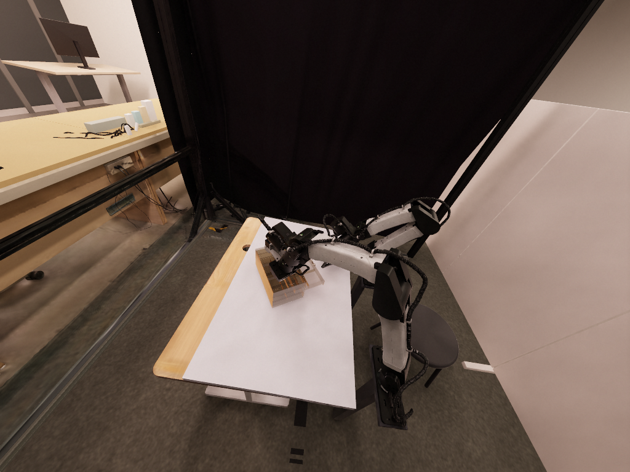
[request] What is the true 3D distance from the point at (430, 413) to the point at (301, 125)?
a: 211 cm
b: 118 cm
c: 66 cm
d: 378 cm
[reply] a
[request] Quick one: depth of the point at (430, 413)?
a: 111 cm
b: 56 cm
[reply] a
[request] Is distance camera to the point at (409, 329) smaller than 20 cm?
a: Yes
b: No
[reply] b
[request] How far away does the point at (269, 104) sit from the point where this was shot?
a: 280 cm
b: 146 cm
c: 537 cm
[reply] b
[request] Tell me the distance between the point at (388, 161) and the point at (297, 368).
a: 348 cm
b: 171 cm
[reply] b
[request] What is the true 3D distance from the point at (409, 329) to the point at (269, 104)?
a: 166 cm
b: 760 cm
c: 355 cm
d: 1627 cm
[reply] a
